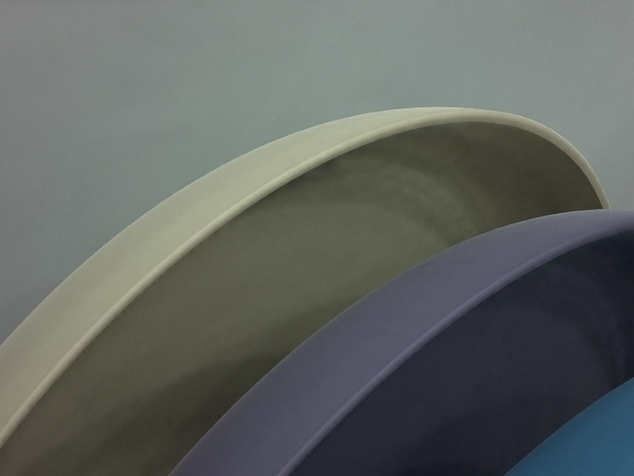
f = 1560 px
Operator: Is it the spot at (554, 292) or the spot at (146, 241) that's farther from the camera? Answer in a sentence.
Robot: Checking the spot at (554, 292) against the spot at (146, 241), the farther from the camera turns out to be the spot at (554, 292).
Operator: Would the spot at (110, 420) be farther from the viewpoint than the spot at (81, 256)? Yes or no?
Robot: no
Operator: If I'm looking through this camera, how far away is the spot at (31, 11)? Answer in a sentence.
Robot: The depth of the spot at (31, 11) is 29.7 cm.
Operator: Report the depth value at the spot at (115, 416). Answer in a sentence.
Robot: The depth of the spot at (115, 416) is 26.0 cm.
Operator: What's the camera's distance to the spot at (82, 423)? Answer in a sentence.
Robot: The scene depth at the spot at (82, 423) is 25.4 cm.
